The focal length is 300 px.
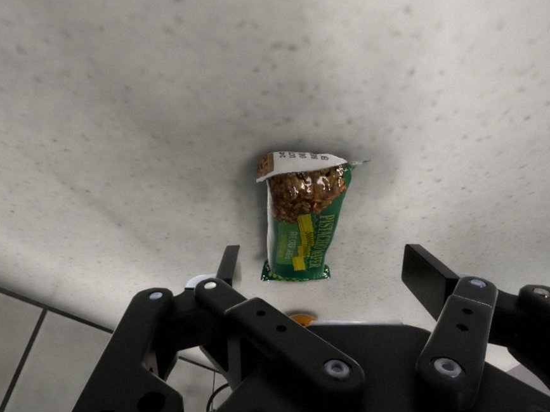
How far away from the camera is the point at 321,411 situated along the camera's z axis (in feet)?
0.220

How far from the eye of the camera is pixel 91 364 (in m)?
0.345

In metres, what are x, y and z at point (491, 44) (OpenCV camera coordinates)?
(0.084, -0.063, 0.117)

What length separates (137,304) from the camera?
0.323 ft

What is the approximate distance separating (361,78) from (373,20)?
0.022 metres

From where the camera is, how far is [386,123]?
0.477 feet

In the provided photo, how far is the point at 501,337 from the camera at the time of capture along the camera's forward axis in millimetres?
111

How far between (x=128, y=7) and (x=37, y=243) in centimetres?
19.5

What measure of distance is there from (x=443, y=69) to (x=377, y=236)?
131mm

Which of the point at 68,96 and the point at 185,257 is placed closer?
the point at 68,96

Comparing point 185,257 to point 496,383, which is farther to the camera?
point 185,257

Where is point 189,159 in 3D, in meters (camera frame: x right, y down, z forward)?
(-0.045, -0.025, 0.157)

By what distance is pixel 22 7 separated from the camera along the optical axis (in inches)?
3.88

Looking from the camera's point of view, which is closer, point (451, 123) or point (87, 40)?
point (87, 40)

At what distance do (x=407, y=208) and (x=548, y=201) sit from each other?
92 mm

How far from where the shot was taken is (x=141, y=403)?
0.215 ft

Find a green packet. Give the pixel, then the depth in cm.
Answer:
(302,244), 18.7 cm

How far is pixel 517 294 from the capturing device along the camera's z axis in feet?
1.108
